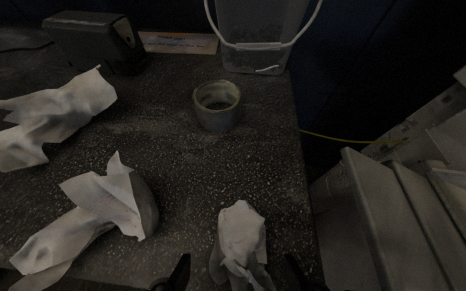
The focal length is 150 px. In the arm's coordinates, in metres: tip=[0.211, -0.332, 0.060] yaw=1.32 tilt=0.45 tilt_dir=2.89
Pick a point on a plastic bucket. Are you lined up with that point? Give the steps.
Plastic bucket: at (255, 42)
Going straight down, the gripper lands at: (236, 254)
Gap right in the picture: about 0.040 m
Gap up in the picture: about 0.353 m
Picture right, in the arm's axes = (cos(yaw), sin(yaw)) = (cos(1.32), sin(1.32)) = (0.248, 0.969)
Picture up, in the arm's axes = (-sin(yaw), cos(yaw)) = (-0.969, 0.248)
Move = gap right * picture right + gap up * picture up = 0.040 * (0.248, 0.969) + 0.353 * (-0.969, 0.248) = (-0.332, 0.126) m
Goal = tip + move = (0.211, -0.332) + (-0.332, 0.126) = (-0.121, -0.206) m
Distance to move = sqrt((-0.332)^2 + 0.126^2) = 0.355 m
Lined up (within 0.02 m)? 0.355 >= 0.02, so no
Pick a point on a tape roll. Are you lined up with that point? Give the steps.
Tape roll: at (222, 121)
Going straight down, the gripper lands at: (236, 254)
Gap right in the picture: about -0.021 m
Gap up in the picture: about 0.180 m
Picture right, in the arm's axes = (cos(yaw), sin(yaw)) = (cos(1.32), sin(1.32)) = (0.248, 0.969)
Picture up, in the arm's axes = (-sin(yaw), cos(yaw)) = (-0.969, 0.248)
Move = gap right * picture right + gap up * picture up = -0.021 * (0.248, 0.969) + 0.180 * (-0.969, 0.248) = (-0.180, 0.024) m
Goal = tip + move = (0.211, -0.332) + (-0.180, 0.024) = (0.031, -0.308) m
Distance to move = sqrt((-0.180)^2 + 0.024^2) = 0.182 m
Lined up (within 0.02 m)? 0.182 >= 0.02, so no
